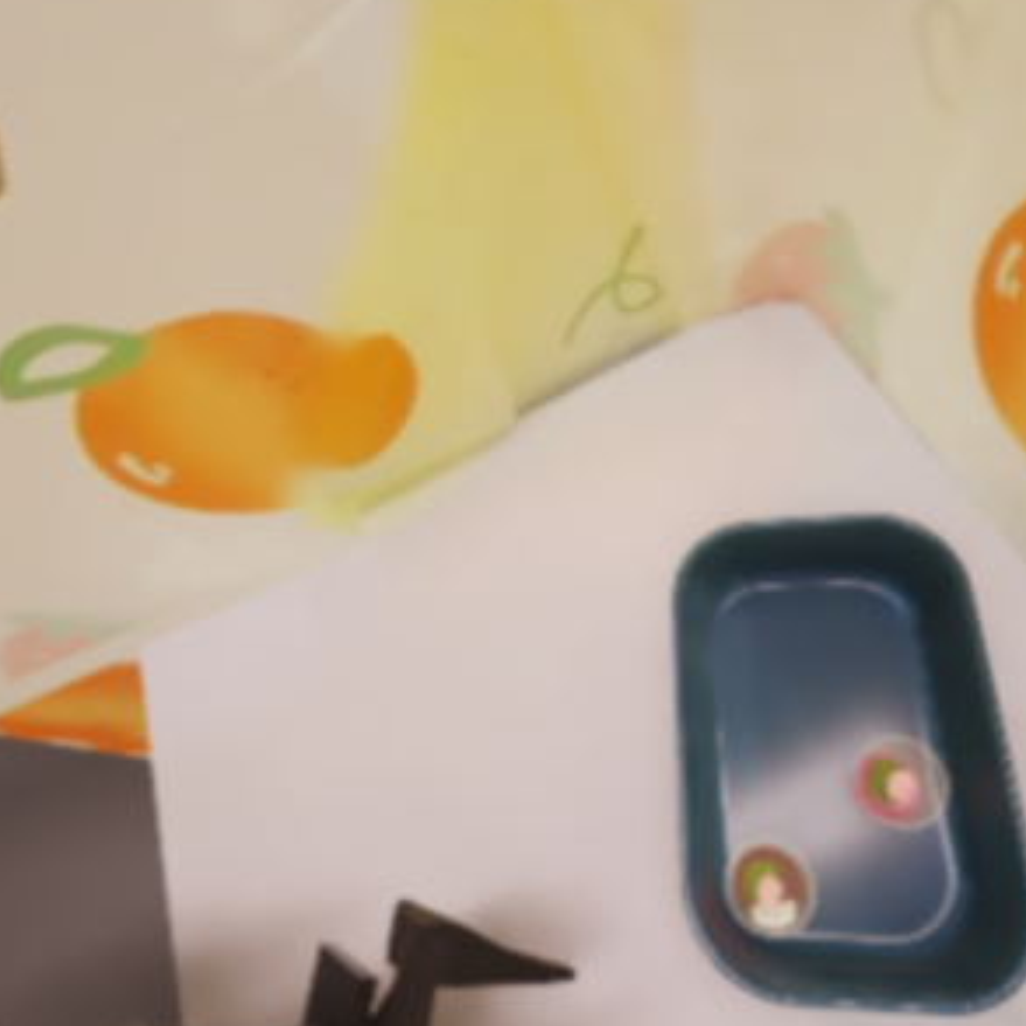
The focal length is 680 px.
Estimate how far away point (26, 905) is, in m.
1.24
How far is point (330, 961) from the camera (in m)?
0.26
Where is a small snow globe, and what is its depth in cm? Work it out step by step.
Pixel: (775, 905)
Endpoints: (739, 918), (801, 856)
Span in the image = sqrt((801 - 739)**2 + (918 - 856)**2) = 88 px
True span ~ 4.3 cm
Depth = focal length * true span / span in the image = 680 * 4.3 / 88 = 33.2 cm
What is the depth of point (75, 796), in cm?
131.5
